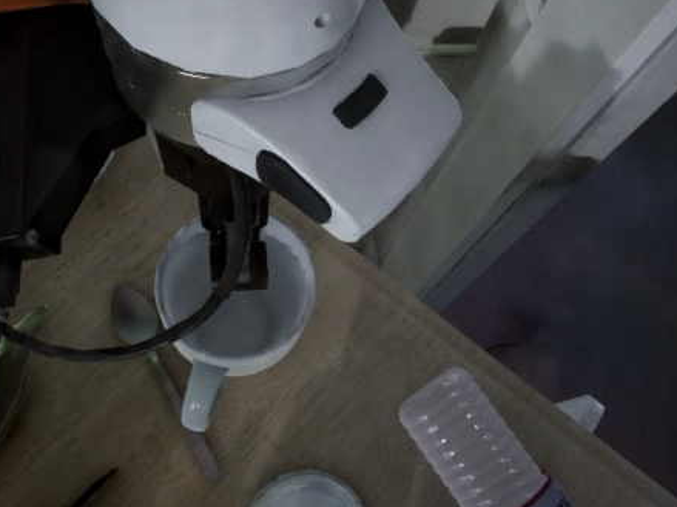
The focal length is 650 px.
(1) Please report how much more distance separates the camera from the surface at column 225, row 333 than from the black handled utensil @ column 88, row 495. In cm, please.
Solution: about 7.1 cm
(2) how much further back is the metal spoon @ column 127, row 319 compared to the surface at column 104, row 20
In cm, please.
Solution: about 27.6 cm
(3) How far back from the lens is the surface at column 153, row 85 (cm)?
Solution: about 20.1 cm
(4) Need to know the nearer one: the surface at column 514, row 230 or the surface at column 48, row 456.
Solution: the surface at column 48, row 456
